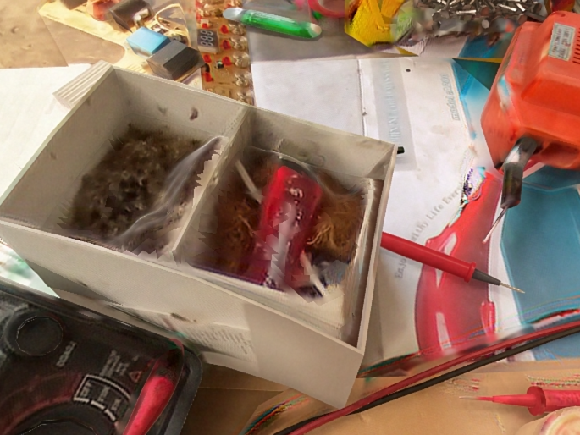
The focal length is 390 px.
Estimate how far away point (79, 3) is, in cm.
44.5
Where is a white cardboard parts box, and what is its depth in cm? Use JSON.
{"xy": [292, 238], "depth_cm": 17.5}
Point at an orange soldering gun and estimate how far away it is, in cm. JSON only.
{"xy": [551, 94], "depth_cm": 24.7}
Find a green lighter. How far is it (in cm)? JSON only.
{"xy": [237, 14], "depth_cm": 40.8}
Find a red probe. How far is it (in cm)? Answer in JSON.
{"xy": [559, 399], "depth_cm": 19.8}
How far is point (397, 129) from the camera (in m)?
0.32
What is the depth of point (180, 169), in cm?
18.9
